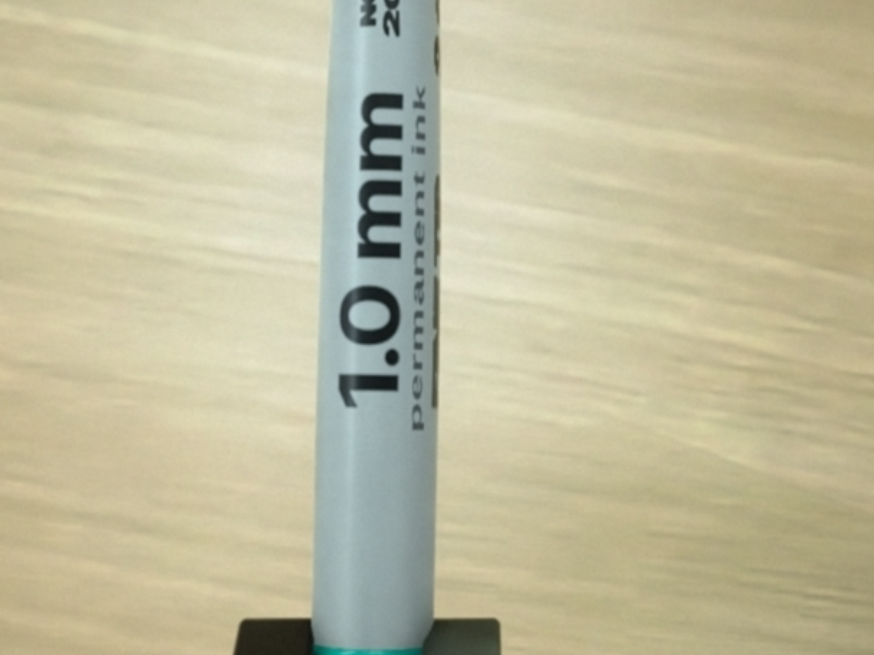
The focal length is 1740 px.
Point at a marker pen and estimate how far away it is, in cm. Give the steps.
Pixel: (387, 279)
Opposite edges: (321, 190), (440, 193)
Size in pixels = √((440 - 321)² + (193 - 190)²) = 119 px
Actual size ≈ 1.1 cm
Depth = focal length · actual size / size in pixels = 1740 · 1.1 / 119 = 16.1 cm
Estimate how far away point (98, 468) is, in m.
0.31
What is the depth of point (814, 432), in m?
0.31
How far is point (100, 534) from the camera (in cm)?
31.8
